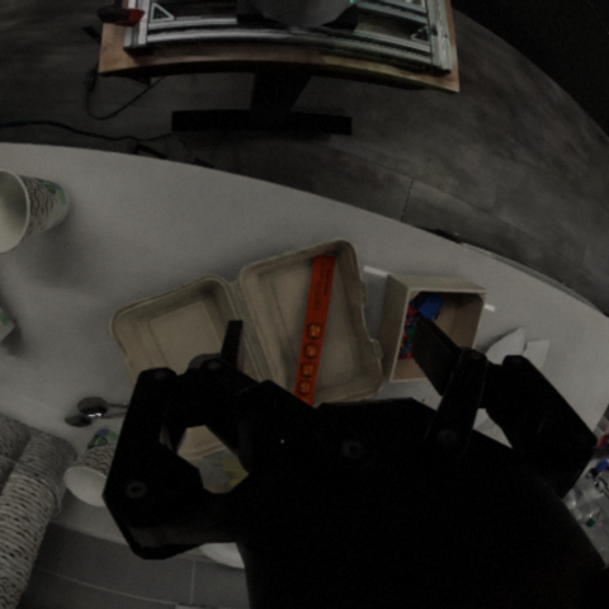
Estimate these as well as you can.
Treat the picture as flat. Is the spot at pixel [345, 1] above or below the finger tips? above
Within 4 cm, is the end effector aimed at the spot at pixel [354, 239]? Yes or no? no
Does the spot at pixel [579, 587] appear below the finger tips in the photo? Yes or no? yes
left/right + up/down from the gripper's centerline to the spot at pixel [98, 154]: left: 23.7 cm, up: 11.8 cm
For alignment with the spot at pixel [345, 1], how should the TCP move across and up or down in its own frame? right: 7.8 cm, up: 33.6 cm
